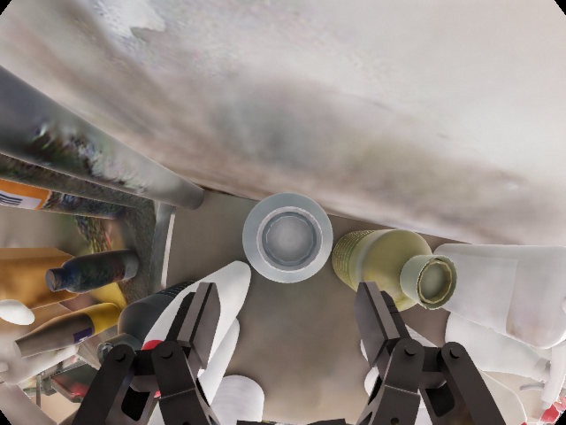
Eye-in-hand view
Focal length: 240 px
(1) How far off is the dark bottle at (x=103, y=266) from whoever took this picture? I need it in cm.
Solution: roughly 26.3 cm
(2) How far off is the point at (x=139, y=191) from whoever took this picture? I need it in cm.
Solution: roughly 20.2 cm
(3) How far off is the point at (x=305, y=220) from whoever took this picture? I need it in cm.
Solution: roughly 15.5 cm
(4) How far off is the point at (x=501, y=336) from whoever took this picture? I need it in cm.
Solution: roughly 21.1 cm
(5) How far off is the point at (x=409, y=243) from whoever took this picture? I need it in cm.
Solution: roughly 19.8 cm
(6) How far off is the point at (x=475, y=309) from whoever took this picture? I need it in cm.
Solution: roughly 21.1 cm
